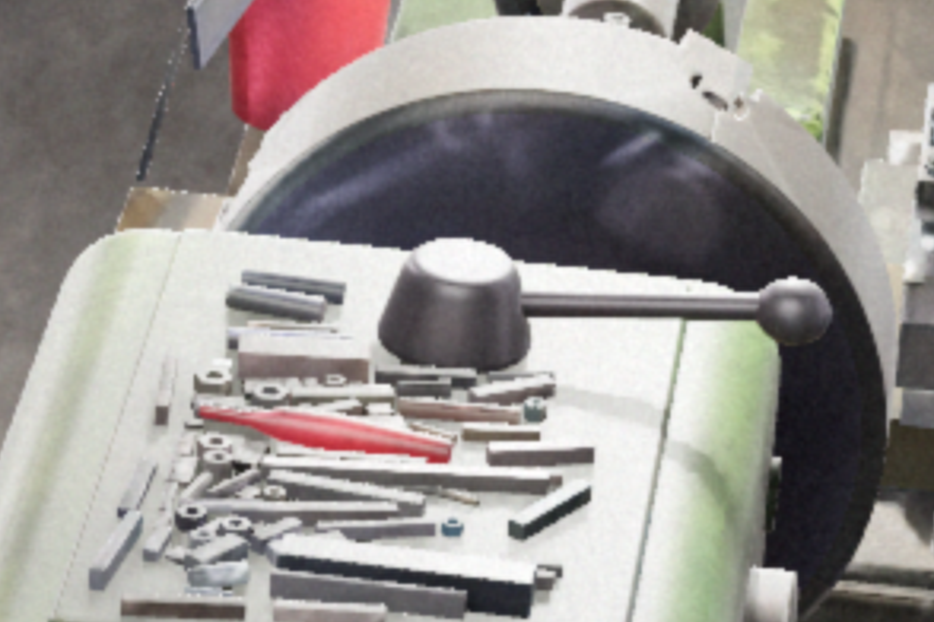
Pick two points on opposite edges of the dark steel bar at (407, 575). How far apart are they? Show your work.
Real size: about 12.6 cm
Edges: (276, 559), (533, 592)
Apparent size = sqrt((533 - 276)^2 + (592 - 559)^2) = 259 px
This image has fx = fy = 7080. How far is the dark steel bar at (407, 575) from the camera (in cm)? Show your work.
Depth = focal length * real size / apparent size = 7080 * 12.6 / 259 = 344.4 cm
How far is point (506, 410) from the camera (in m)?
3.594
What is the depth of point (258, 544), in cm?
346.5
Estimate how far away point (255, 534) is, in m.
3.467
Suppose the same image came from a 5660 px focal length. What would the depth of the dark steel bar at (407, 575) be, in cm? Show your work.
Depth = focal length * real size / apparent size = 5660 * 12.6 / 259 = 275.4 cm
